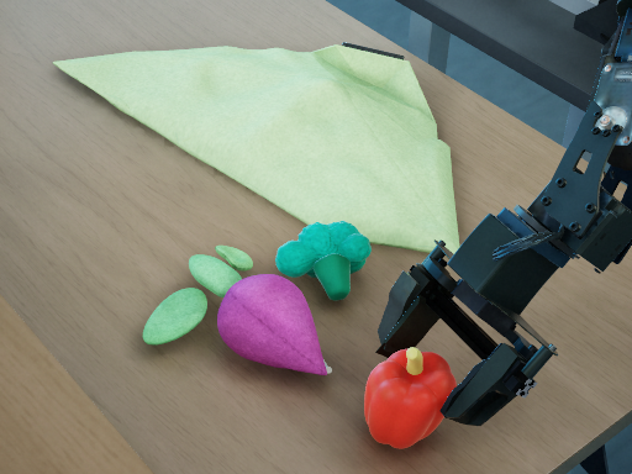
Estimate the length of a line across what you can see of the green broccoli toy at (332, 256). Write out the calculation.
True size ≈ 4.2 cm
Edges: (298, 238), (357, 270)
Size in pixels = sqrt((357 - 298)^2 + (270 - 238)^2) = 67 px
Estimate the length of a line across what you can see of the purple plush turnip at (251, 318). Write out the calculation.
True size ≈ 5.4 cm
Edges: (219, 333), (303, 295)
Size in pixels = sqrt((303 - 219)^2 + (333 - 295)^2) = 92 px
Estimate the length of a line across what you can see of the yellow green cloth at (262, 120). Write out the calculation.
True size ≈ 29.9 cm
Edges: (70, 76), (451, 164)
Size in pixels = sqrt((451 - 70)^2 + (164 - 76)^2) = 391 px
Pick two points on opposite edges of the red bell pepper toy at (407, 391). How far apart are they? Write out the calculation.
True size ≈ 5.5 cm
Edges: (388, 444), (423, 352)
Size in pixels = sqrt((423 - 388)^2 + (444 - 352)^2) = 98 px
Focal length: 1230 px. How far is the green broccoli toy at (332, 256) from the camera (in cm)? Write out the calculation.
Depth = focal length * true size / size in pixels = 1230 * 4.2 / 67 = 77.1 cm
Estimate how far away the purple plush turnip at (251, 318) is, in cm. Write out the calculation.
Depth = focal length * true size / size in pixels = 1230 * 5.4 / 92 = 72.2 cm
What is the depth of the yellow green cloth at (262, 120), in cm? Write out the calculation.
Depth = focal length * true size / size in pixels = 1230 * 29.9 / 391 = 94.1 cm
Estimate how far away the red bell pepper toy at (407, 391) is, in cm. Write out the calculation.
Depth = focal length * true size / size in pixels = 1230 * 5.5 / 98 = 69.0 cm
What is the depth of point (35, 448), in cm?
54.5
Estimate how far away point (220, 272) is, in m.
0.748
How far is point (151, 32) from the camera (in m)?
1.007
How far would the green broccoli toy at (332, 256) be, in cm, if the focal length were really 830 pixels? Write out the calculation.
Depth = focal length * true size / size in pixels = 830 * 4.2 / 67 = 52.0 cm
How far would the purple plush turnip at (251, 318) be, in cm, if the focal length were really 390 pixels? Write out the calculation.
Depth = focal length * true size / size in pixels = 390 * 5.4 / 92 = 22.9 cm
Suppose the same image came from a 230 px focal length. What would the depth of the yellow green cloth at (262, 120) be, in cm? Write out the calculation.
Depth = focal length * true size / size in pixels = 230 * 29.9 / 391 = 17.6 cm
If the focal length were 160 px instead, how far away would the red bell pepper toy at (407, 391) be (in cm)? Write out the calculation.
Depth = focal length * true size / size in pixels = 160 * 5.5 / 98 = 9.0 cm
